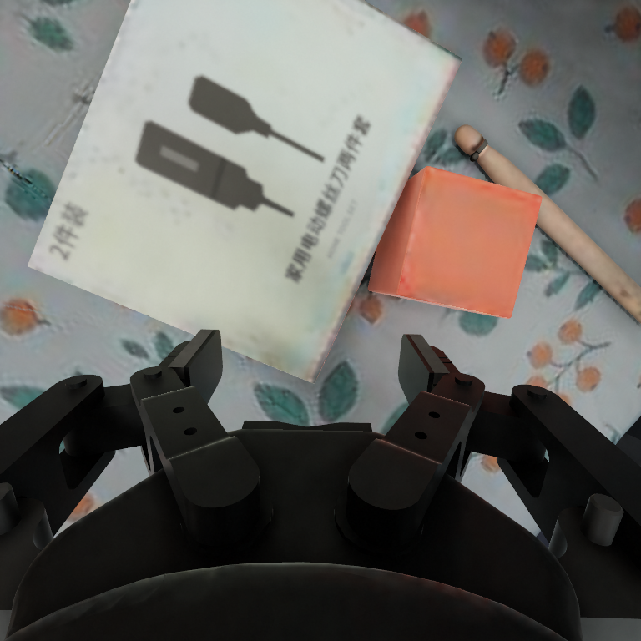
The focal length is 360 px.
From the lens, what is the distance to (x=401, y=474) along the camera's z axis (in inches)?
2.36

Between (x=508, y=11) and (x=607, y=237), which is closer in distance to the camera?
(x=508, y=11)

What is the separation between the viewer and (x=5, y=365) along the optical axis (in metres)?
0.24

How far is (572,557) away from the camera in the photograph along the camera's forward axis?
6.3 cm

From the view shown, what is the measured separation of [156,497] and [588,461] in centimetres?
8.6

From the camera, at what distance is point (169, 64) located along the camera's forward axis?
0.18 meters

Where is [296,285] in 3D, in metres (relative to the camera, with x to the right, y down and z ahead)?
(-0.013, -0.020, 0.205)

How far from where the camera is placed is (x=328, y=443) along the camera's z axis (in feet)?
0.26

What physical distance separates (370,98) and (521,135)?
0.13 metres

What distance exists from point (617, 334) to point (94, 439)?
1.156 ft

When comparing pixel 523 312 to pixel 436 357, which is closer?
pixel 436 357

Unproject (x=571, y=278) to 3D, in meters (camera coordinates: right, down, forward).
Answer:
(0.192, -0.032, 0.278)

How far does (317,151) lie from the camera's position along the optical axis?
0.20 meters

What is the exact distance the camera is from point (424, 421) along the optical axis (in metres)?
0.08

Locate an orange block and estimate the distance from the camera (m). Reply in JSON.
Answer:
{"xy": [441, 214], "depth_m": 0.191}

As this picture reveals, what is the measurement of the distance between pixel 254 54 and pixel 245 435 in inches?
7.73

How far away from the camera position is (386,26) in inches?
7.63

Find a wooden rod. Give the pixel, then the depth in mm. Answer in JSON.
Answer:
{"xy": [619, 290], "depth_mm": 268}

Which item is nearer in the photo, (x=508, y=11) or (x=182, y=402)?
(x=182, y=402)
